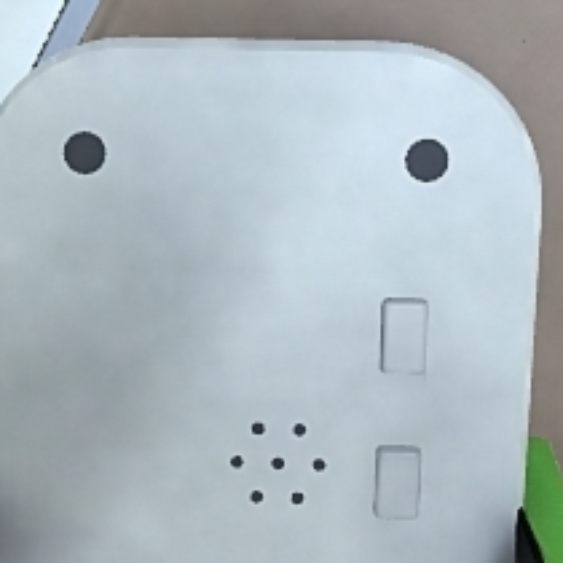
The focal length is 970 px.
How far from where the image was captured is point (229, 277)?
12.7 cm

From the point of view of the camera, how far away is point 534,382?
186mm

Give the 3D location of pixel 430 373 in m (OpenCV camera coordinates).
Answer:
(0.019, 0.012, 0.129)

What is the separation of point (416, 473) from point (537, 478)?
0.069 feet

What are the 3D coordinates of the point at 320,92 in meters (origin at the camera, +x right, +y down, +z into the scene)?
(0.005, -0.024, 0.122)

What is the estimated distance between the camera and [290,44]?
0.122 metres

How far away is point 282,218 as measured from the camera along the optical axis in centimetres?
12.5

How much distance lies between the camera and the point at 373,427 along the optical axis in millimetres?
131

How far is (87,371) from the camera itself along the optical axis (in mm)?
129

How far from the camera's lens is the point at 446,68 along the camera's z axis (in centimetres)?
12.2

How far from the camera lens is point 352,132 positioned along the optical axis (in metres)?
0.123

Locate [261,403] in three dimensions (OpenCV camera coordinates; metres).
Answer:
(-0.003, 0.016, 0.130)

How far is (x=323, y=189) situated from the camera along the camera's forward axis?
4.91 inches
